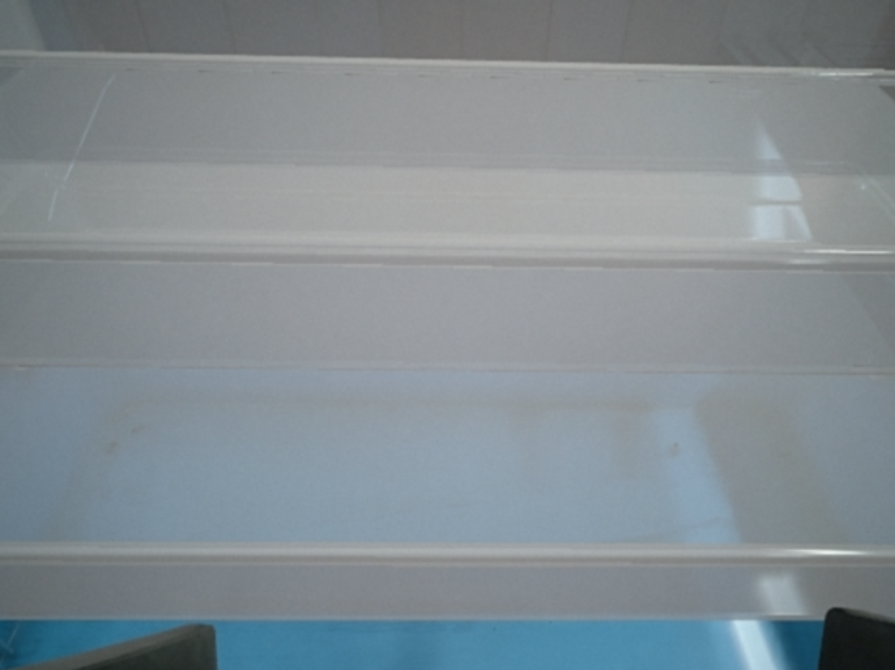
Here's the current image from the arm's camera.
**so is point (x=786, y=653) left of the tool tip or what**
No.

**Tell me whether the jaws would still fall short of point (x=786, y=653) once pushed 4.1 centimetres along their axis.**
Yes.

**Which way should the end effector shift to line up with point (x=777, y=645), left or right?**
right

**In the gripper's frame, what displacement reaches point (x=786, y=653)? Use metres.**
It's 0.085 metres right, 0.052 metres down and 0.091 metres forward.

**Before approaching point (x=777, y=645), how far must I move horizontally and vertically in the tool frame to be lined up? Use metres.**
Move 0.083 metres right and 0.051 metres down.

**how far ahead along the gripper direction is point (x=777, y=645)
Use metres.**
Looks like 0.093 metres.

